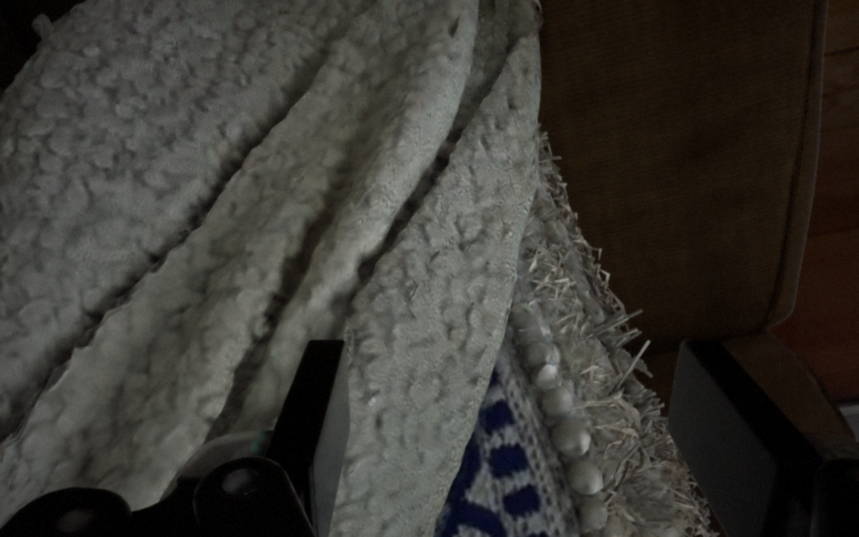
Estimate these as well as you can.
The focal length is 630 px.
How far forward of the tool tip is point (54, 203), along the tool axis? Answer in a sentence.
The remaining forward travel before the fingers are even with point (54, 203) is 14.2 centimeters.
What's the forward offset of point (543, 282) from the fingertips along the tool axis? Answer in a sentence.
In the pointing direction, the distance still to close between the jaws and point (543, 282) is 21.0 centimeters.
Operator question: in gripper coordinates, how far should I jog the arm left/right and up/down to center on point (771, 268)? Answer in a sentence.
In the gripper's own frame, pointing the fingers straight at point (771, 268) calls for a shift of 25.0 centimeters to the right and 11.7 centimeters down.
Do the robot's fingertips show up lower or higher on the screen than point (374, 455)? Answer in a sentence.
In the picture, the robot's fingertips appear higher than point (374, 455).
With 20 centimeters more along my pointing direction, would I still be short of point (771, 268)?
yes
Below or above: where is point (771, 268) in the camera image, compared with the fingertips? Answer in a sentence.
In the camera image, point (771, 268) is above the fingertips.
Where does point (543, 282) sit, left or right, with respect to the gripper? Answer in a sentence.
Point (543, 282) is positioned to the gripper's right.
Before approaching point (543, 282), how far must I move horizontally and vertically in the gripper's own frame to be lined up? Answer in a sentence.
The in-plane displacement from the gripper axis to point (543, 282) amounts to 4.7 centimeters to the right and 7.1 centimeters down.
